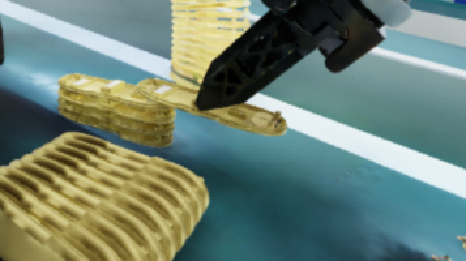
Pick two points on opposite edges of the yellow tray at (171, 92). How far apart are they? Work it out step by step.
Real size ≈ 9.7 cm
Edges: (135, 87), (287, 128)
Size in pixels = sqrt((287 - 135)^2 + (128 - 87)^2) = 157 px
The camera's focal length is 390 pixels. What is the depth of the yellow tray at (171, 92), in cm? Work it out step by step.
Distance from the camera = focal length * real size / size in pixels = 390 * 9.7 / 157 = 24.1 cm
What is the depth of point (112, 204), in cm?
17.4
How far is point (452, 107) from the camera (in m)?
0.503
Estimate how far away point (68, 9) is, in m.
0.676
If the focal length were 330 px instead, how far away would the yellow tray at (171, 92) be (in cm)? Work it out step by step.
Distance from the camera = focal length * real size / size in pixels = 330 * 9.7 / 157 = 20.4 cm
